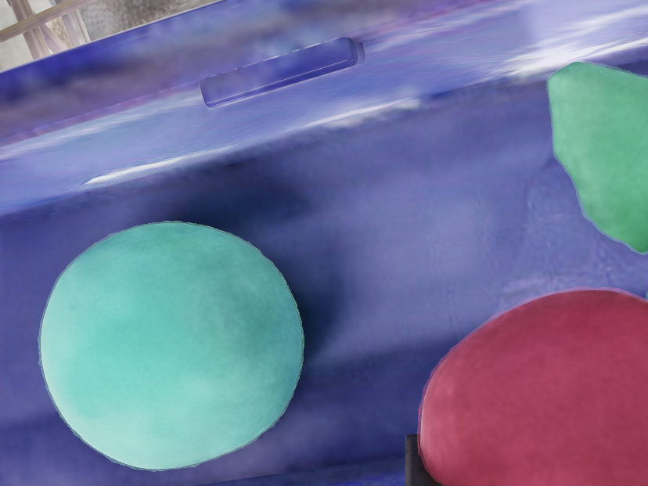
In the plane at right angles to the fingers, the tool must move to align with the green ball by 8 cm to the left and 0 cm up.
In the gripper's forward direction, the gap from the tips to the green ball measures 6 cm.
